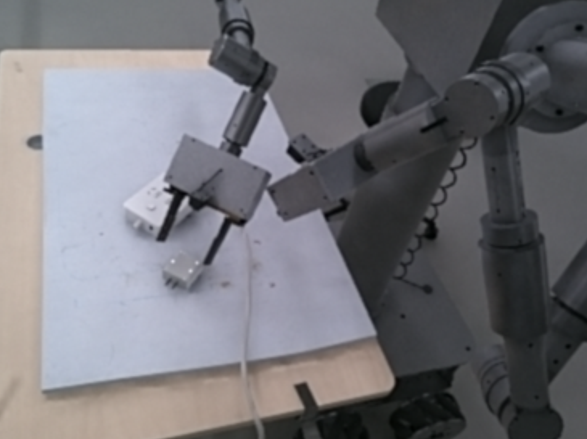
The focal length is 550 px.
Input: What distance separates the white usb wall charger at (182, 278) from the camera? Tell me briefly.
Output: About 34.4in from the camera.
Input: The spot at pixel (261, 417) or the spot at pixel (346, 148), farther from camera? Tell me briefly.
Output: The spot at pixel (261, 417), by depth.
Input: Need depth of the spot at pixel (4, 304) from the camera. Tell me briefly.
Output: 32.8in or so.
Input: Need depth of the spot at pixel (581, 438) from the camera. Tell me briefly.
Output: Roughly 63.1in.
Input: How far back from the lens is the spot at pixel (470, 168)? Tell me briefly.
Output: Depth: 94.9in.
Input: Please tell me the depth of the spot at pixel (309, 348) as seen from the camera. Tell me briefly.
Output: I'd say 34.1in.
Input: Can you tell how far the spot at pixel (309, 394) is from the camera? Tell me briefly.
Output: Close to 32.5in.
